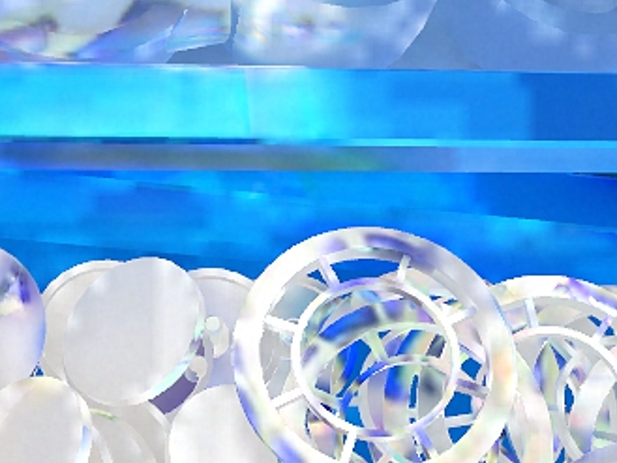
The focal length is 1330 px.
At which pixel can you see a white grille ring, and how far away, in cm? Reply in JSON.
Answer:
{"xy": [248, 360], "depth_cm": 27.0}

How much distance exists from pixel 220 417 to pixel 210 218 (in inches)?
1.96

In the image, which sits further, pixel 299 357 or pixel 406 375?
pixel 406 375

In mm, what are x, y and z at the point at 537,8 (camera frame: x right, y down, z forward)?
(47, -46, 273)

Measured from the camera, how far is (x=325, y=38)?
27.7 centimetres

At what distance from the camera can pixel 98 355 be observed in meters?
0.276

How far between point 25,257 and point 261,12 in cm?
8.2

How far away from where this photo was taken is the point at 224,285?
304 mm

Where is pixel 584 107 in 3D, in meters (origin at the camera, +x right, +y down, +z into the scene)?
(0.054, -0.024, 0.260)

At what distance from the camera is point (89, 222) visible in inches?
12.01

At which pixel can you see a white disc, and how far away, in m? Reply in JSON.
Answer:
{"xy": [51, 432], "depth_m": 0.257}

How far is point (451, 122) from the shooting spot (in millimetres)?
256

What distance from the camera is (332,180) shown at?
299 mm

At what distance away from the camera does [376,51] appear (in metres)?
0.286

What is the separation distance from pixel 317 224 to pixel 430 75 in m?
0.058

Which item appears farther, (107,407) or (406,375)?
(406,375)

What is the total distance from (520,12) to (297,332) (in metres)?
0.080

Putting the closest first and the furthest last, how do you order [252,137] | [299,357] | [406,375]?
[252,137] < [299,357] < [406,375]

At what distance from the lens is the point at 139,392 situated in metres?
0.267
